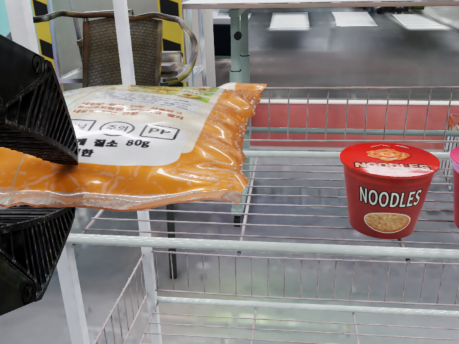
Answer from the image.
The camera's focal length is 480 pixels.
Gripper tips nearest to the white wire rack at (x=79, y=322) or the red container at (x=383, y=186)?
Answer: the red container
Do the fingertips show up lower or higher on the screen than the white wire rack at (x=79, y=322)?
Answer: higher
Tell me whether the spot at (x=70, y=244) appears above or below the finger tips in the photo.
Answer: below
